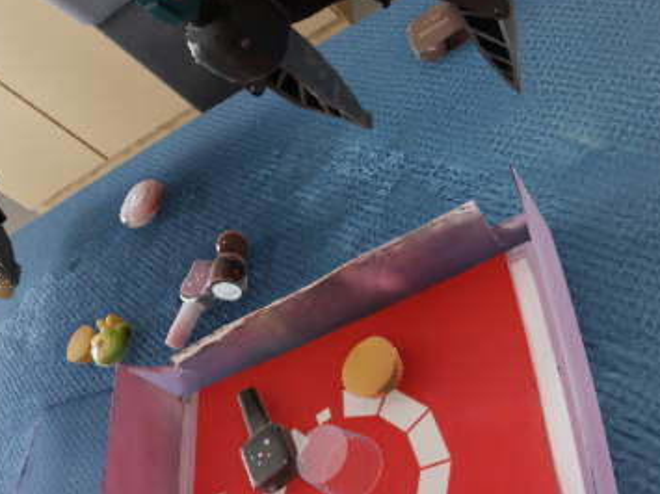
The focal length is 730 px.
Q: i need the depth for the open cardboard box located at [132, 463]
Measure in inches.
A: 19.5 inches
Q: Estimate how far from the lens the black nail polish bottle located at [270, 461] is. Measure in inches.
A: 17.7 inches
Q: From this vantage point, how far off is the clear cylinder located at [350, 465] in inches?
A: 15.9 inches
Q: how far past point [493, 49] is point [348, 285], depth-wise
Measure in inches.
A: 7.5 inches
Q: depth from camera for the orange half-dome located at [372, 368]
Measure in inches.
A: 17.4 inches
